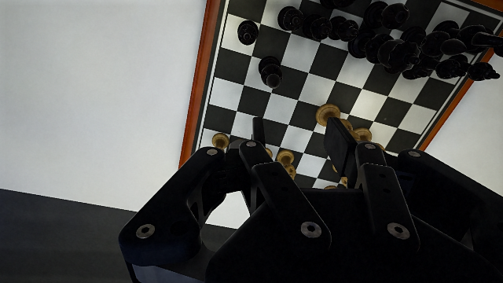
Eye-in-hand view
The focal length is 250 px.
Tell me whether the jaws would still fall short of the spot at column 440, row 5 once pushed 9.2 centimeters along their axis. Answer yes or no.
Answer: yes
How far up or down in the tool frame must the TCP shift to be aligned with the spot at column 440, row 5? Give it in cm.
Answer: up: 7.2 centimeters
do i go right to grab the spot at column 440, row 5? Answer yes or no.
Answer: yes
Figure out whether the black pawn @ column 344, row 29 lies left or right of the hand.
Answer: right
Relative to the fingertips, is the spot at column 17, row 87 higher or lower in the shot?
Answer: higher
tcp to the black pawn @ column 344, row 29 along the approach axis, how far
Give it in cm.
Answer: 13.5 centimeters
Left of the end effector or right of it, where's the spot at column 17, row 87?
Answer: left
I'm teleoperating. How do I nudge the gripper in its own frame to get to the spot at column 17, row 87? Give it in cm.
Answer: left: 36.2 centimeters, down: 3.2 centimeters, forward: 20.0 centimeters
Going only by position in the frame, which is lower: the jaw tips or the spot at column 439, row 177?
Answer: the spot at column 439, row 177
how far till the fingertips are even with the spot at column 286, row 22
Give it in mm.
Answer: 139 millimeters
